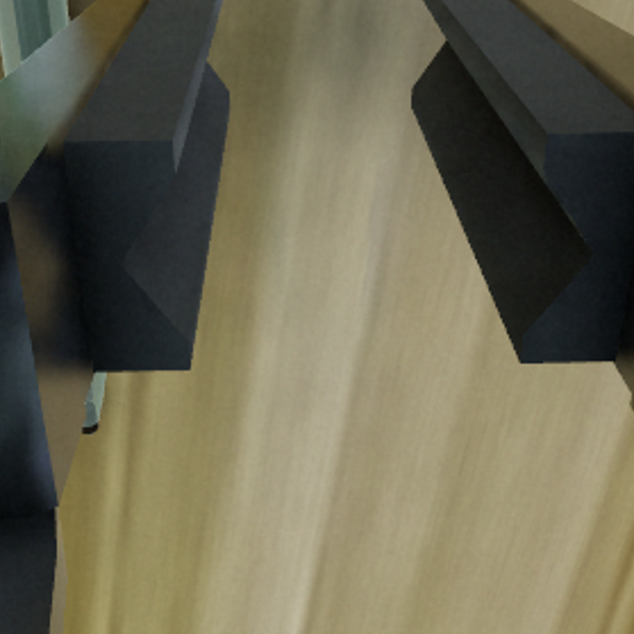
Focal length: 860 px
Prompt: Tell me the horizontal and vertical moves to align the end effector with the spot at (x=223, y=557).
Response: Left 1.9 centimeters, down 12.8 centimeters.

Prompt: In the wrist camera image, what side-to-side and up-down translation aligns the tool tip with the spot at (x=607, y=569)?
Response: Right 8.5 centimeters, down 16.5 centimeters.

Prompt: please estimate depth for the spot at (x=223, y=557)
Response: 19.7 centimeters.

